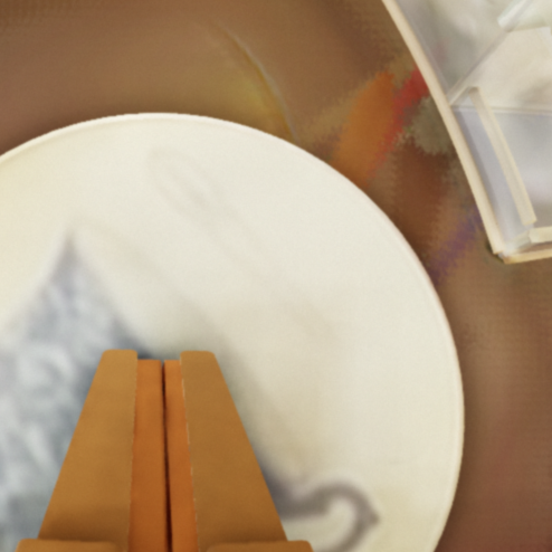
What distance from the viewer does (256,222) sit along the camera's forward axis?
81mm

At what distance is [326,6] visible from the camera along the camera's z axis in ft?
0.353

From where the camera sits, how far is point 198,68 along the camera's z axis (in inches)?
3.69

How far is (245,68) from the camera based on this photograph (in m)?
0.096

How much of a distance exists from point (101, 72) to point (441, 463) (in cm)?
9.1

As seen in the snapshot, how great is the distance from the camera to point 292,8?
0.105m

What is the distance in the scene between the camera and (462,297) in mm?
93

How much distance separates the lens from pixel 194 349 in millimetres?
72

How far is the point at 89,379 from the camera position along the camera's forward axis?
0.221 feet

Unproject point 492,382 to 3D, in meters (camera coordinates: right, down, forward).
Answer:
(0.041, 0.018, 0.090)

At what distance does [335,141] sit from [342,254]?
0.084 ft

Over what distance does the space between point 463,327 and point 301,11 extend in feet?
0.241

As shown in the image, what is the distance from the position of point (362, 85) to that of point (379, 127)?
10 millimetres

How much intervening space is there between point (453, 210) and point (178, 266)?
5.6cm

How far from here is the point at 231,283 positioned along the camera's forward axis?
0.077 m

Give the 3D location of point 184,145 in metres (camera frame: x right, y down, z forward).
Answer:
(-0.014, -0.021, 0.082)

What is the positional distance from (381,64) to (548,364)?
70 mm

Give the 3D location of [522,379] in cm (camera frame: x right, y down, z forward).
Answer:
(4.9, 1.8, 9.2)
